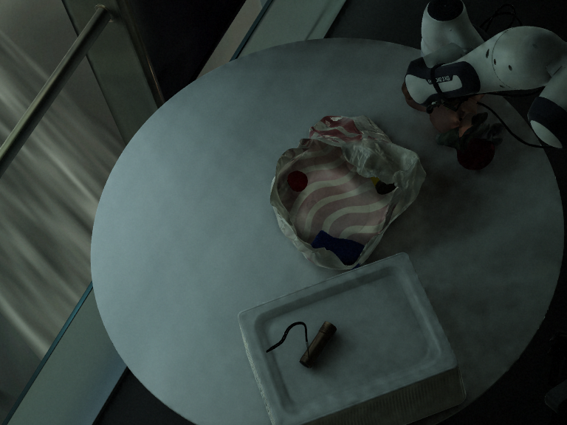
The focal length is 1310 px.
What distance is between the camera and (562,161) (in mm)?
3634

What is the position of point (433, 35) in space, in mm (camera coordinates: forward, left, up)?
(2533, -289, 341)

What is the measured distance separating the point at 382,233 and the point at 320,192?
0.209 m

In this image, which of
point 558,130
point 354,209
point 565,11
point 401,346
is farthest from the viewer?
point 565,11

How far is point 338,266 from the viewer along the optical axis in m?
2.675

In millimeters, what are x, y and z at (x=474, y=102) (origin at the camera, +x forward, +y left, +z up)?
(2839, -413, 239)

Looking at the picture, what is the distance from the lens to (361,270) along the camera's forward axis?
252.4 centimetres

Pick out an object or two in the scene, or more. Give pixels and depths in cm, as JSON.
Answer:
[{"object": "red green artificial plant", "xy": [482, 151], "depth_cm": 274.4}, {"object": "bronze flashlight", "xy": [315, 351], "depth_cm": 243.2}, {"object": "small red ball", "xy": [294, 178], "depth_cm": 279.2}]

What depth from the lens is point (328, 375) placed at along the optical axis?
2.430 metres

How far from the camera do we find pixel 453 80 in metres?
2.369

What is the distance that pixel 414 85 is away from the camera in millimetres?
2495

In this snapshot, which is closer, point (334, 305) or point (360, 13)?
point (334, 305)

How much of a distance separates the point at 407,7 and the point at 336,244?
1.465 meters

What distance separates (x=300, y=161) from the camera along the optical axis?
9.395 feet

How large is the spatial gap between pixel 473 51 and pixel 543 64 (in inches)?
7.41

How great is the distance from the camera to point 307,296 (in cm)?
251.2

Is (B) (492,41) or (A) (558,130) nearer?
(A) (558,130)

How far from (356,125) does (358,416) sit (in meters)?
0.699
